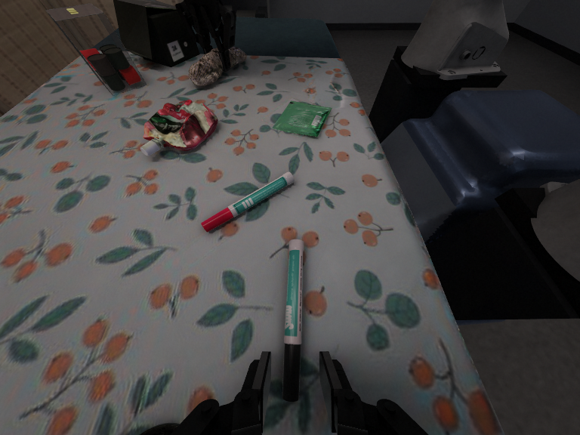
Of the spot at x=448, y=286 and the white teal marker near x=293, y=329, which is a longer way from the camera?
spot at x=448, y=286
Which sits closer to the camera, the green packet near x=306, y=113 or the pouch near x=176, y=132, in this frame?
pouch
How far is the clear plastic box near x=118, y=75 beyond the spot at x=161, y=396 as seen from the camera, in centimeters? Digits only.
22.3
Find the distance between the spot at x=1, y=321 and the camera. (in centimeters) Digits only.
18.0
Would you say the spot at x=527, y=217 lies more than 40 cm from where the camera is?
no
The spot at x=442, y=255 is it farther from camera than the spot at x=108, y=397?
yes
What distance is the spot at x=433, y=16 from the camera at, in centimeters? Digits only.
38.3
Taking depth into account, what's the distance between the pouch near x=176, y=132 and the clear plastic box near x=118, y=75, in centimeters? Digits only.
25.0
